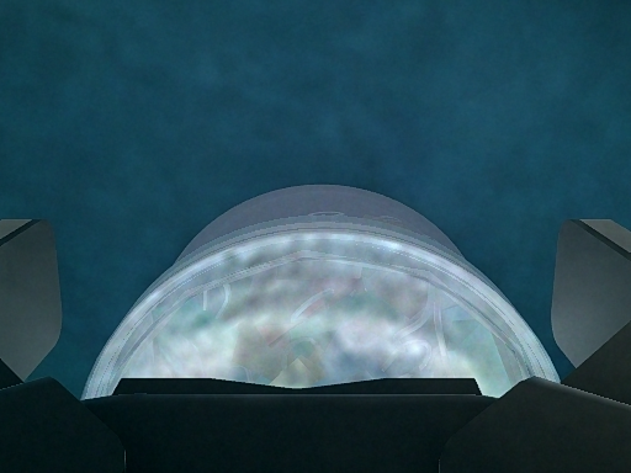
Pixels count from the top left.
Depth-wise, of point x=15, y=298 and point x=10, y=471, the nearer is point x=10, y=471.
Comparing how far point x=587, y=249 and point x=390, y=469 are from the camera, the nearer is point x=390, y=469.
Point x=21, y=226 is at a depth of 0.11 m.
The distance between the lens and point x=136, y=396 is 0.06 m.
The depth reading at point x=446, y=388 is 0.06 m.
